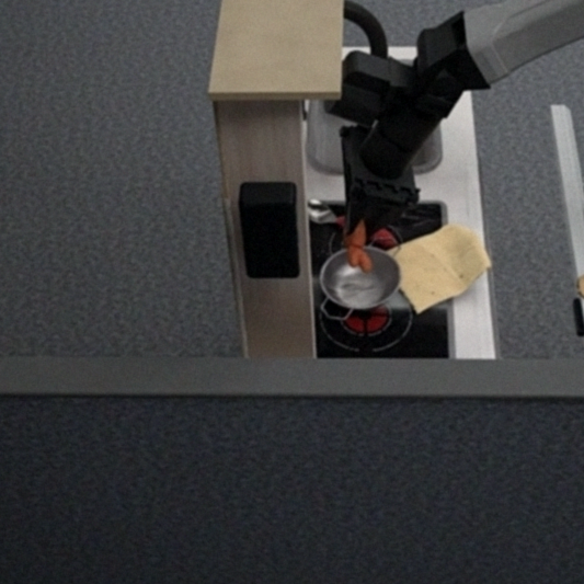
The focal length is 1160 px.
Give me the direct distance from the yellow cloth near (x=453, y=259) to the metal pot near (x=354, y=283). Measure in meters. about 0.13m
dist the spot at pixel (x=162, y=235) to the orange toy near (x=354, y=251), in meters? about 1.11m
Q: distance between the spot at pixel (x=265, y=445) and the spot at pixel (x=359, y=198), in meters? about 0.31m
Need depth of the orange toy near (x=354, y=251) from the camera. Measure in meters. about 1.32m
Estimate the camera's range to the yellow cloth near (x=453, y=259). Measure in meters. about 1.41m
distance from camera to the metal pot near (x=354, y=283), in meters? about 1.40m
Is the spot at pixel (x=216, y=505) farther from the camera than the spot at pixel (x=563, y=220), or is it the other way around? the spot at pixel (x=563, y=220)
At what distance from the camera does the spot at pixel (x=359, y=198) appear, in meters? about 1.28m
